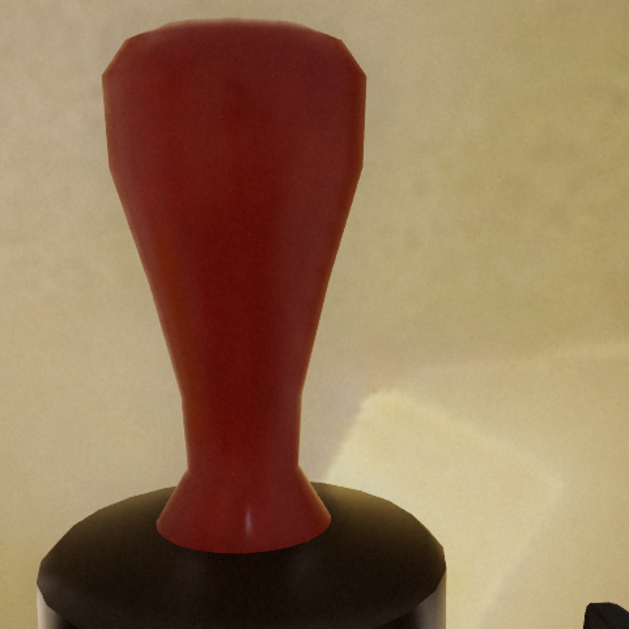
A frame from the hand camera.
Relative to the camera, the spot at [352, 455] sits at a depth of 5.0 inches.
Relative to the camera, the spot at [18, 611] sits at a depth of 5.4 inches.
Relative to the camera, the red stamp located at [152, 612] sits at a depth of 3.5 inches.
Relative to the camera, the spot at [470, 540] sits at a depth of 5.1 inches.
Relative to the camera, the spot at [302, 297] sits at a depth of 3.8 inches.
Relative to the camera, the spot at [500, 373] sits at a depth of 4.8 inches.
